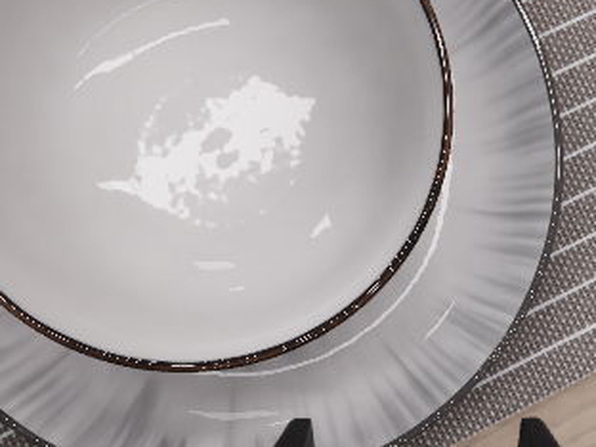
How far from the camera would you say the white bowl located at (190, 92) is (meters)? 0.242
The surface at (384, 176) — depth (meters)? 0.225
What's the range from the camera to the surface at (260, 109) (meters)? 0.241
